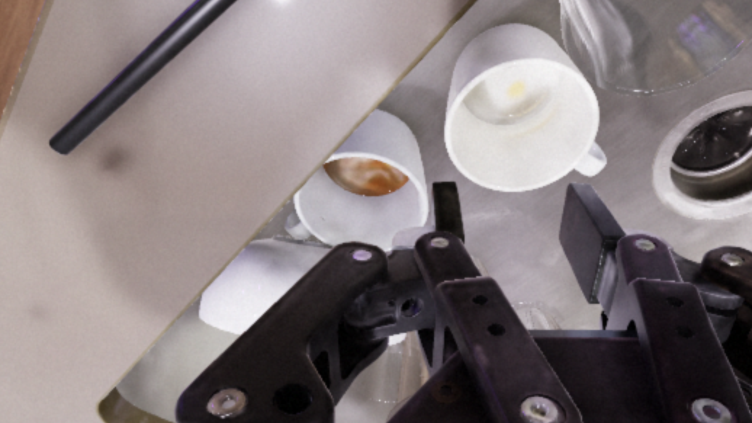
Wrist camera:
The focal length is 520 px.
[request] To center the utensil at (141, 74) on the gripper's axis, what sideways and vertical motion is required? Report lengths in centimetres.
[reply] left: 11.5 centimetres, up: 4.1 centimetres
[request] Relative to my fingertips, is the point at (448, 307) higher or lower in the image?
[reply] lower
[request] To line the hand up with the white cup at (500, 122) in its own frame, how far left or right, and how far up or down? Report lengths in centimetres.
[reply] right: 2.9 centimetres, down: 3.6 centimetres
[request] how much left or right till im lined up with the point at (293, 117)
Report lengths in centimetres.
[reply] left: 7.1 centimetres
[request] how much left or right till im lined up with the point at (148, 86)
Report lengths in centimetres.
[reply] left: 11.8 centimetres
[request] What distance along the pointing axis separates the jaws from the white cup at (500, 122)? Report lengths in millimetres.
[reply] 211 millimetres
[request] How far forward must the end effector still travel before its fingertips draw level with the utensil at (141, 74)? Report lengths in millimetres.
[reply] 13 millimetres
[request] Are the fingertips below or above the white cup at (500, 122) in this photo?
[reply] below
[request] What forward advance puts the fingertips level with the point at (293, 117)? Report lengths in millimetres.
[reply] 21 millimetres
